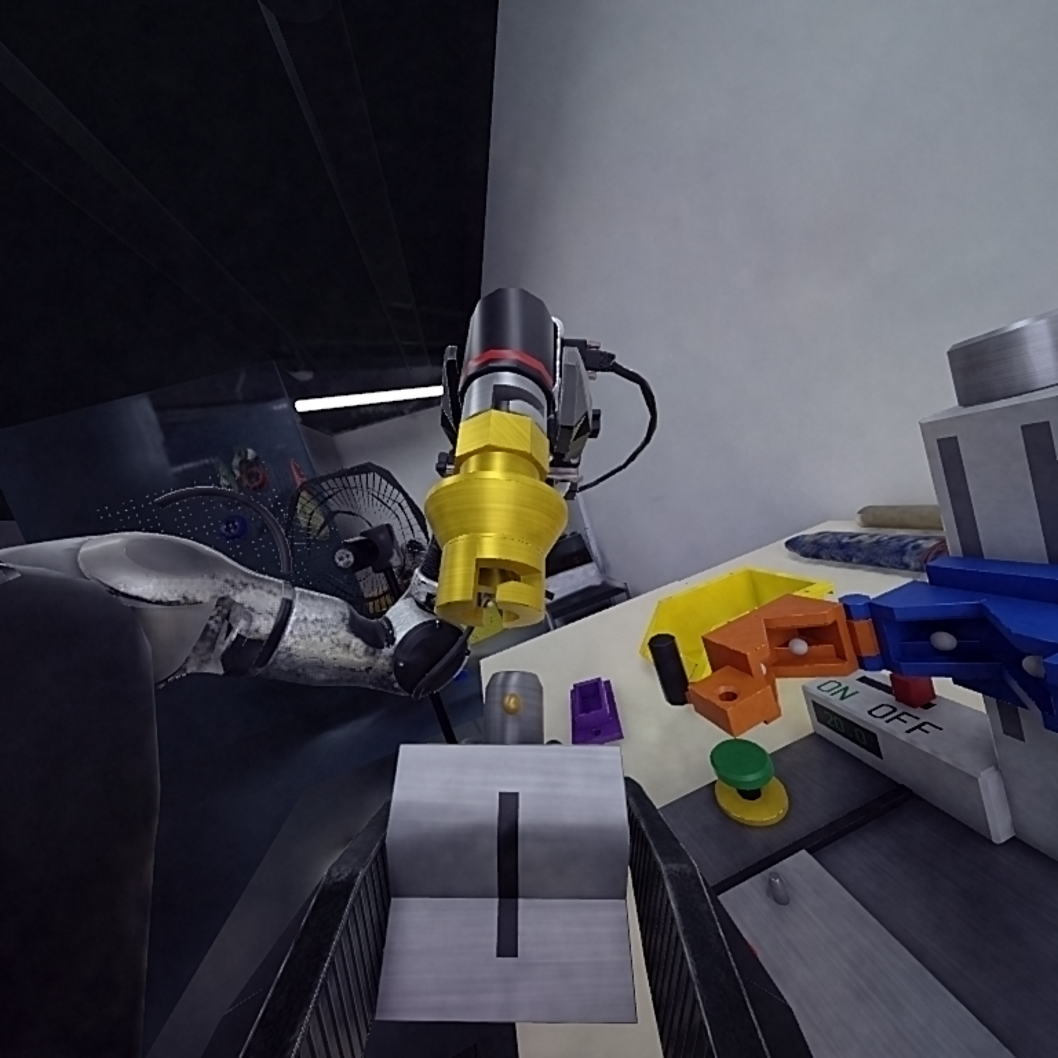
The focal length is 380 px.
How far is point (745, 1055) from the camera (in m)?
0.046
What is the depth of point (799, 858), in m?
0.200
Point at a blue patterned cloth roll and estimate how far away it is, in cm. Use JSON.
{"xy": [918, 547], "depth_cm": 48.1}
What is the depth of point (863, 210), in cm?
59.7
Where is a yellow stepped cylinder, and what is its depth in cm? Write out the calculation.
Pixel: (499, 456)
Edge pixels: (424, 514), (567, 514)
Size in the image = 567 - 424 = 143 px
True size ≈ 4.1 cm
Distance from the camera = focal length * true size / size in the image = 380 * 4.1 / 143 = 10.9 cm
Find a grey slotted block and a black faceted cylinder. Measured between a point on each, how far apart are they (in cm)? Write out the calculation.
Grey slotted block: pixel (529, 814), depth ≈ 7.2 cm
Black faceted cylinder: pixel (500, 323), depth ≈ 13.4 cm
Difference across the image ≈ 12.9 cm
Depth difference = 13.4 - 7.2 = 6.2 cm
Distance = sqrt(difference across the image^2 + depth difference^2) = sqrt(12.9^2 + 6.2^2) = 14.3 cm
